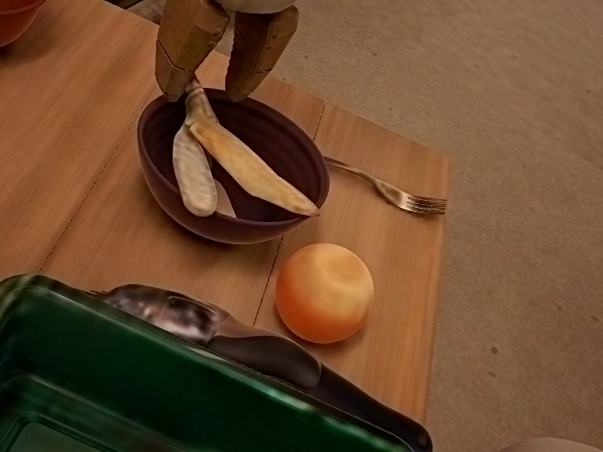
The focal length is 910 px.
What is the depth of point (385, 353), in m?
0.698
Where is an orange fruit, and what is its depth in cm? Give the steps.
Position in the image: (318, 306)
Endpoints: (324, 243), (324, 343)
Size in pixels = 343 − 243 = 100 px
True size ≈ 7.3 cm
Distance from the camera = focal length × true size / size in pixels = 910 × 7.3 / 100 = 66.4 cm
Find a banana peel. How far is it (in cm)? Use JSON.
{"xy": [191, 183], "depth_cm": 65.2}
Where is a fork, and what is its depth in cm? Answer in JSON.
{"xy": [418, 203], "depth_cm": 84.5}
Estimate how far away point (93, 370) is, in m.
0.550
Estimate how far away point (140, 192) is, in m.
0.722
